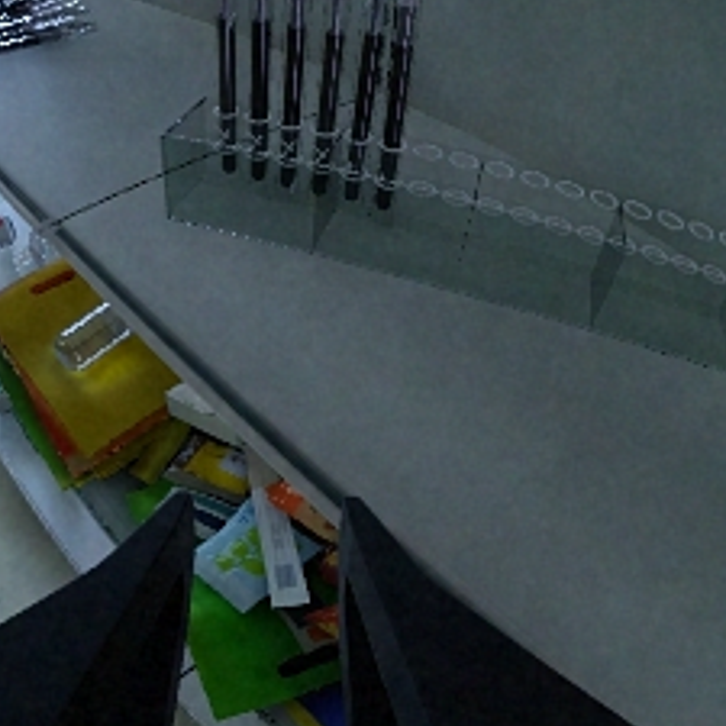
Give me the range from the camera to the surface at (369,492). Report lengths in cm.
That's 22.9 cm.
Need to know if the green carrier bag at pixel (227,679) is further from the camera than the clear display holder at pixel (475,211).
Yes
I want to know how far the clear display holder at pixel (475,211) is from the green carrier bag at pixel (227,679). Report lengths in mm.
Approximately 565 mm.
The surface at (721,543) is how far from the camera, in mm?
That's 227 mm.
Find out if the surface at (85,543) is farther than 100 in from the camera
No
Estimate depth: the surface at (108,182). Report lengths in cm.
Depth: 34.0 cm.
